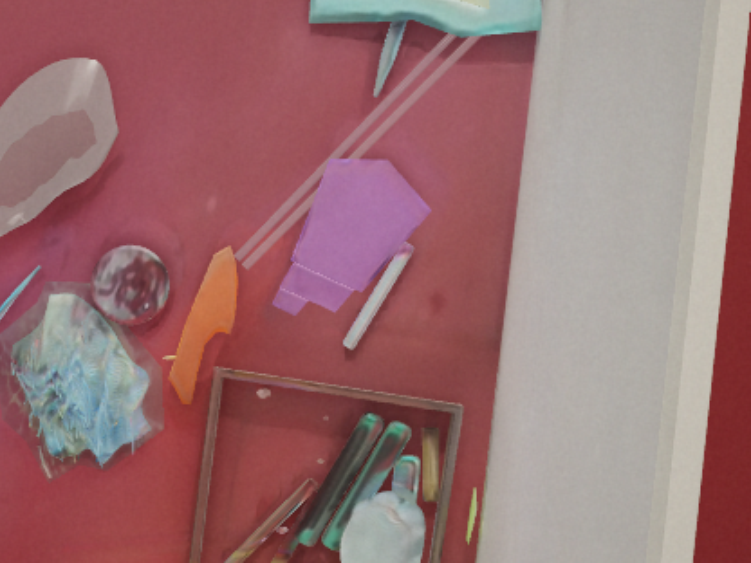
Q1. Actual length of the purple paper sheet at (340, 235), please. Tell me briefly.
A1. Somewhere around 0.14 m.

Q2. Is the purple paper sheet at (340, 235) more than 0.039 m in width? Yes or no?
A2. Yes.

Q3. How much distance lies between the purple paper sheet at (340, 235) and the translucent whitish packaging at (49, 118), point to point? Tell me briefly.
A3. That's roughly 0.27 m.

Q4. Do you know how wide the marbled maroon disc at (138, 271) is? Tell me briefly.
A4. I'd say 0.07 m.

